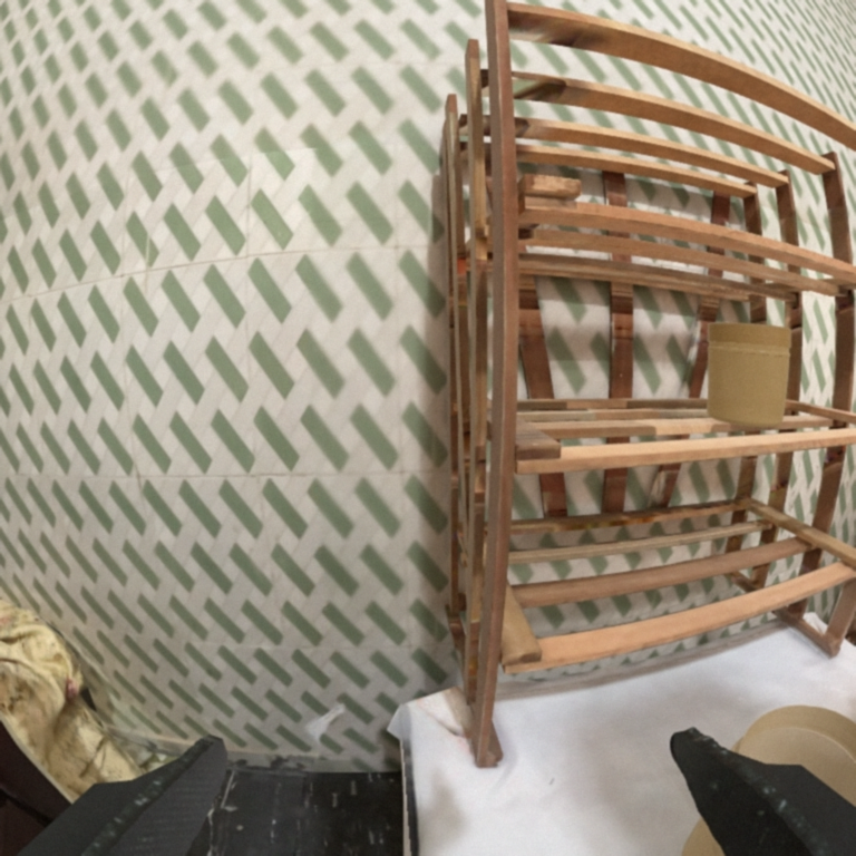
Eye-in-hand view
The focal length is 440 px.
(1) What distance along the pointing axis separates the jaws from pixel (472,382)? Spell it out.
Solution: three hundred two millimetres
(2) Give the vertical distance between the gripper's pointing direction and pixel (606,207) in the hand-mounted camera view. Spell it out.
Solution: up two hundred thirty-nine millimetres
(3) Give the horizontal offset in the image from the fingertips to the wooden shelf rack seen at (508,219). Spell it out.
Solution: right forty-seven millimetres
(4) Estimate the sideways and vertical offset of the small tan container seen at (743,400) from the gripper's line of sight. Spell it out.
Solution: right three hundred twenty-five millimetres; up one hundred twenty-five millimetres
(5) Where is pixel (678,621) left-right relative to the gripper fingers, and how far? Spell it out.
Solution: right two hundred thirty-nine millimetres
(6) Along the approach axis only, how far from the fingertips to the small tan container seen at (743,400)? Spell it out.
Solution: two hundred eighty-four millimetres
(7) Please report the left/right offset of pixel (606,207) from the gripper. Spell it out.
Solution: right one hundred seventeen millimetres
(8) Is pixel (472,382) to the gripper's left or to its right?
Solution: right
